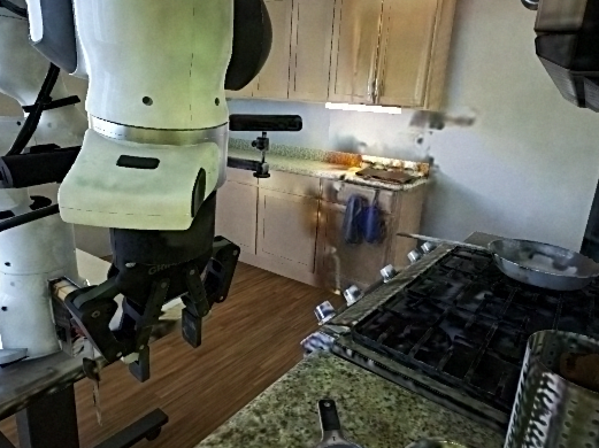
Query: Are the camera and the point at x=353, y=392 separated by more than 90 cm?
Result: no
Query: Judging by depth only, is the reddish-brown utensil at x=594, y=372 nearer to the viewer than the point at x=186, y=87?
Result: no
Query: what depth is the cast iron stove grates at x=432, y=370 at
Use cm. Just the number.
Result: 61.2
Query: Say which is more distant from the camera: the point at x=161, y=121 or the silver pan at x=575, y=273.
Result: silver pan at x=575, y=273
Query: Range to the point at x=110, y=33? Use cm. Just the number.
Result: 20.0
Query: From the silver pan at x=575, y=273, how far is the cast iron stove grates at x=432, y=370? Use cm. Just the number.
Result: 67.4
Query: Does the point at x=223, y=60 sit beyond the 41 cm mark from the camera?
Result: no
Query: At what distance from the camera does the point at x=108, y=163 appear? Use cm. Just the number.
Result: 21.2
